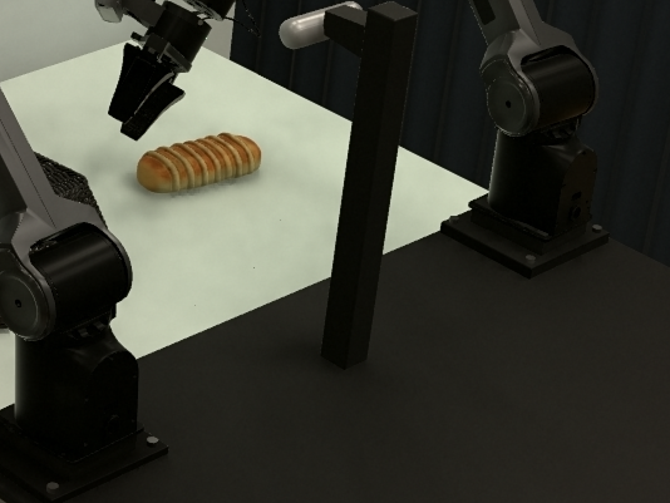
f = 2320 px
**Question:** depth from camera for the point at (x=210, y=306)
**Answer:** 2.28 m

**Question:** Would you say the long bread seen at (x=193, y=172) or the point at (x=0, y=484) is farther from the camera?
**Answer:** the long bread seen at (x=193, y=172)

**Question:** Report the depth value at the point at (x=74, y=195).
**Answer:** 2.25 m

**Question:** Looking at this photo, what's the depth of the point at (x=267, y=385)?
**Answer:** 1.94 m

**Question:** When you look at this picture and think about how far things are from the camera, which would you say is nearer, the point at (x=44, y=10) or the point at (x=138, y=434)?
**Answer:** the point at (x=138, y=434)

